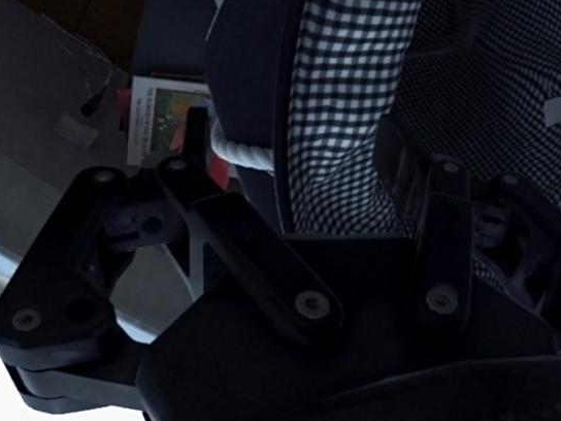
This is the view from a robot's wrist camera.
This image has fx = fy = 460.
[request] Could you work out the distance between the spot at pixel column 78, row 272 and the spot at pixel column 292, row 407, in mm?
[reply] Looks like 46 millimetres.
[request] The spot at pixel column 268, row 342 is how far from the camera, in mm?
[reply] Maybe 78 millimetres.
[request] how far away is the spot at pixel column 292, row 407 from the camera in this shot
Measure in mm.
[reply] 68 millimetres from the camera.
